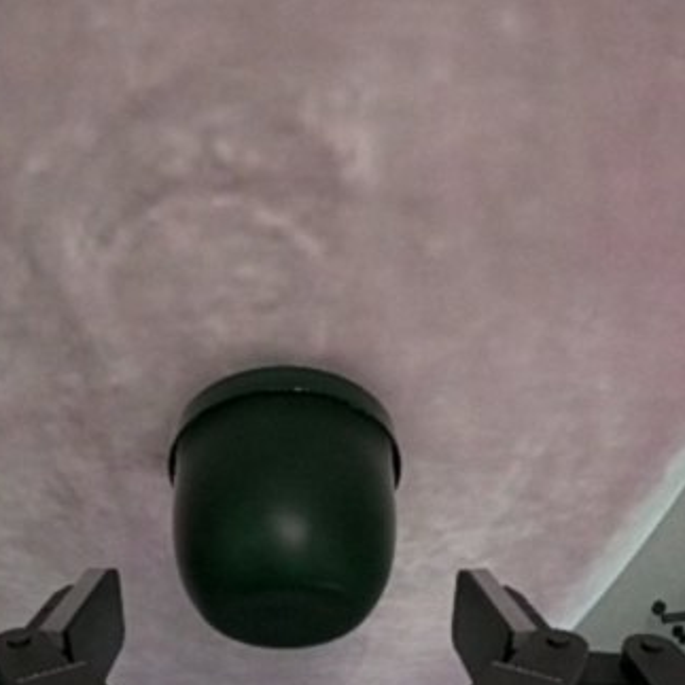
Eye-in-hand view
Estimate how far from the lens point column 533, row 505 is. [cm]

24.4 centimetres

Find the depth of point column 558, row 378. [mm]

202 millimetres

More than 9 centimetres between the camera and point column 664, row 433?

yes

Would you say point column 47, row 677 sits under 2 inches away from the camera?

no

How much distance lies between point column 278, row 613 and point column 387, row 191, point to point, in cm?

12.2 centimetres

